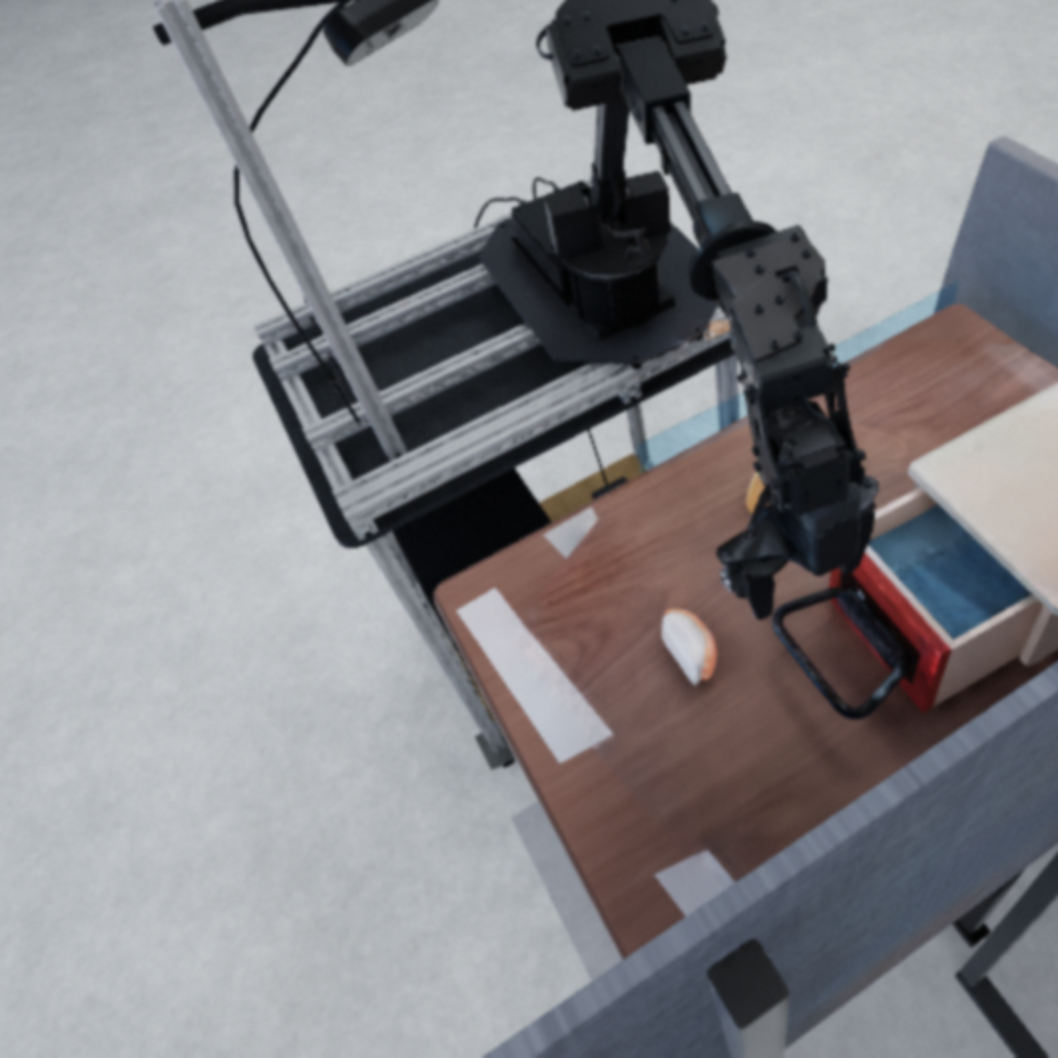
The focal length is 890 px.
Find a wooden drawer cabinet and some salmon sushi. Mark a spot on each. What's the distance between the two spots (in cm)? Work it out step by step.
Wooden drawer cabinet: pixel (1019, 477), depth ≈ 61.0 cm
Salmon sushi: pixel (678, 626), depth ≈ 64.5 cm
Offset across the image ≈ 25.7 cm
Depth offset = 64.5 − 61.0 = 3.5 cm
Straight-line distance = √(offset across the image² + depth offset²) = √(25.7² + 3.5²) = 25.9 cm
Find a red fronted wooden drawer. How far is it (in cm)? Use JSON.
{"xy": [931, 648], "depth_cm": 55.6}
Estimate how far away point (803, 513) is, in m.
0.433
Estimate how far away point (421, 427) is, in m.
0.884
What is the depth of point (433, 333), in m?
0.973
